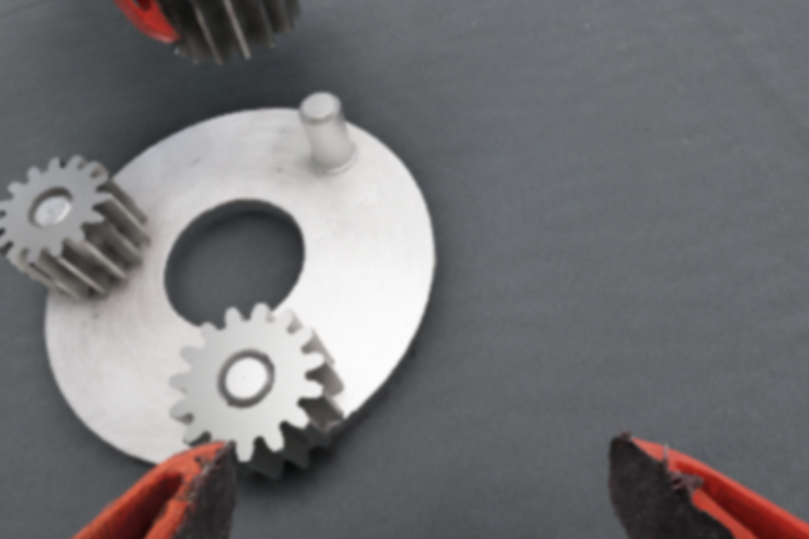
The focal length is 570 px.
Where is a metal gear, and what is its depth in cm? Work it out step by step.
Position in the image: (93, 248)
Edges: (14, 181), (127, 269)
Apparent size = √((127 - 14)² + (269 - 181)²) = 143 px
Physical size ≈ 4.6 cm
Distance from the camera = focal length · physical size / apparent size = 570 · 4.6 / 143 = 18.3 cm
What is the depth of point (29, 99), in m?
0.26
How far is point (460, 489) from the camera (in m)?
0.16
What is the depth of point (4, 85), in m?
0.27
